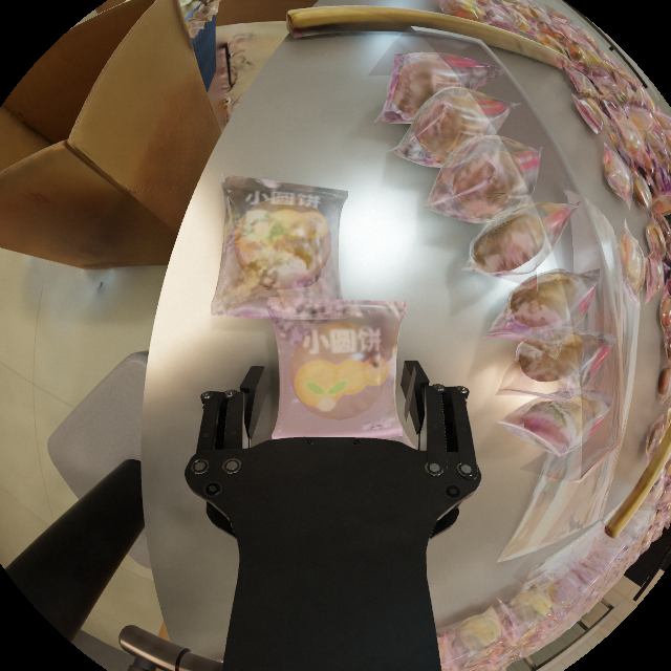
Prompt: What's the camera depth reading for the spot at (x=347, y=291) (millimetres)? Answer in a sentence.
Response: The spot at (x=347, y=291) sits about 165 millimetres away.

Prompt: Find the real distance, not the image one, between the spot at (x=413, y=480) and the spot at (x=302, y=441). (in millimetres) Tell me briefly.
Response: ~36 millimetres

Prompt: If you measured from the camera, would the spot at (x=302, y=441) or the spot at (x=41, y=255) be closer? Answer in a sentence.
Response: It's the spot at (x=302, y=441).

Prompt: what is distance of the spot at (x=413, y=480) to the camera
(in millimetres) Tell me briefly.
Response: 70 millimetres or so.

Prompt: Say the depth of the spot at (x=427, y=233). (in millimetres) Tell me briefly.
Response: Roughly 171 millimetres.

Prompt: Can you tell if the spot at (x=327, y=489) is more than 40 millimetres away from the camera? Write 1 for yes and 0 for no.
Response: 1

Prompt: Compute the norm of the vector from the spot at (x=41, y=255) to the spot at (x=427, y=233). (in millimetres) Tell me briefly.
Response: roughly 893 millimetres

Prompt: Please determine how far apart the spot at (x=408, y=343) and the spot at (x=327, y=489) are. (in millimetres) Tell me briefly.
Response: approx 120 millimetres

